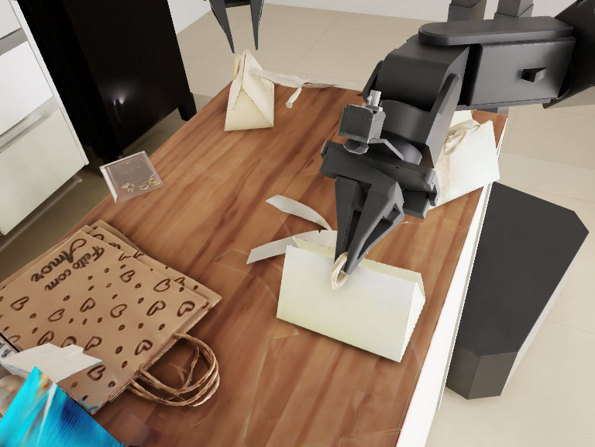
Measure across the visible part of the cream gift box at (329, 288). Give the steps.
True size ~ 13.4 cm
Opposite edges: (282, 271), (417, 320)
Apparent size = sqrt((417 - 282)**2 + (320 - 271)**2) = 144 px
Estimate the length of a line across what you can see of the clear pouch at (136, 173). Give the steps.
True size ~ 6.6 cm
Opposite edges: (107, 185), (154, 167)
Apparent size = sqrt((154 - 107)**2 + (185 - 167)**2) = 50 px
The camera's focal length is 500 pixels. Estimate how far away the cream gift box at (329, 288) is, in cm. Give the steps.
Depth = focal length * true size / apparent size = 500 * 13.4 / 144 = 46.5 cm
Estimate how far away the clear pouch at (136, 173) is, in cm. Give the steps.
Depth = focal length * true size / apparent size = 500 * 6.6 / 50 = 66.0 cm
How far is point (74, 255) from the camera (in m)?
0.564
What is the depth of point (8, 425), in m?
0.308
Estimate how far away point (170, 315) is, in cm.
49.4
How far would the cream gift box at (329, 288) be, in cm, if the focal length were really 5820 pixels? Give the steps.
Depth = focal length * true size / apparent size = 5820 * 13.4 / 144 = 541.6 cm
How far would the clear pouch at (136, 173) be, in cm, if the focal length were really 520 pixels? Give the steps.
Depth = focal length * true size / apparent size = 520 * 6.6 / 50 = 68.6 cm
